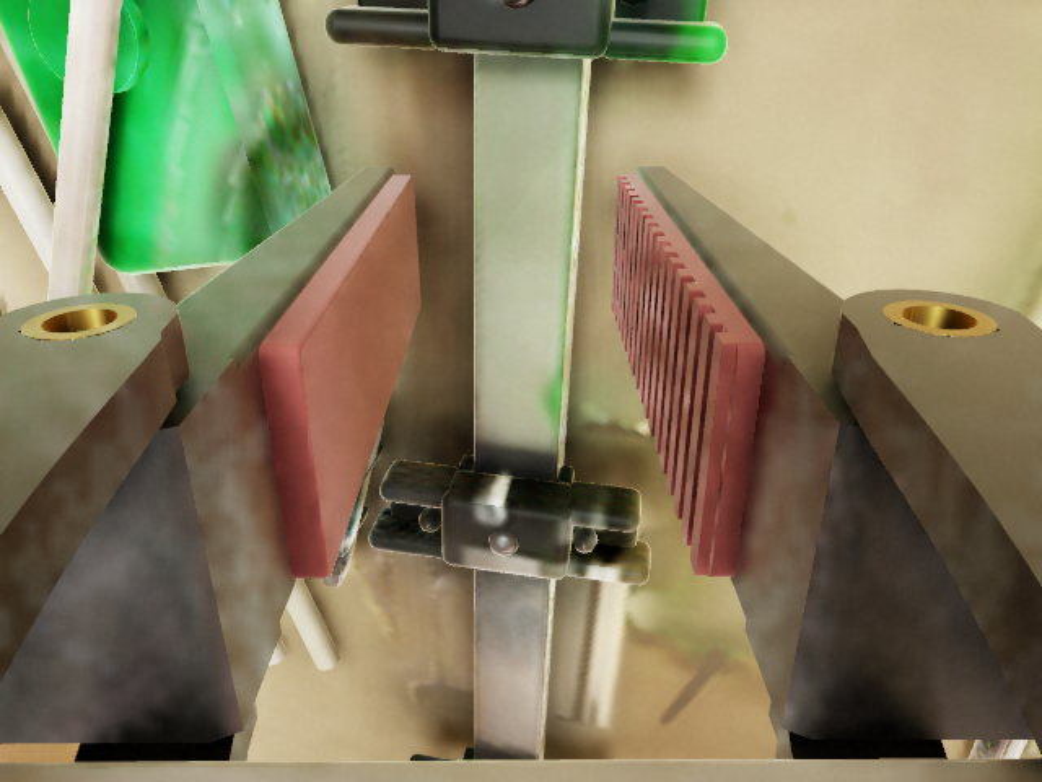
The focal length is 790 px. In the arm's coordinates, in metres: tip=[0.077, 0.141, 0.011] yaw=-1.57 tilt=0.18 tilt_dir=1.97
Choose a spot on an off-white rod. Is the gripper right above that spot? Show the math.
Off-white rod: at (316, 634)
Going straight down, the gripper lands at: (519, 238)
Gap right in the picture: about -0.052 m
Gap up in the picture: about -0.107 m
Picture right, in the arm's axes = (cos(yaw), sin(yaw)) = (cos(-1.57), sin(-1.57)) = (0.001, -1.000)
Picture up, in the arm's axes = (-sin(yaw), cos(yaw)) = (1.000, 0.001)
Move = gap right * picture right + gap up * picture up = -0.052 * (0.001, -1.000) + (-0.107) * (1.000, 0.001) = (-0.107, 0.052) m
New position = tip + move = (0.077, 0.141) + (-0.107, 0.052) = (-0.030, 0.193) m
Length of the move = sqrt((-0.107)^2 + 0.052^2) = 0.119 m
Lined up (within 0.02 m)? 0.119 >= 0.02, so no
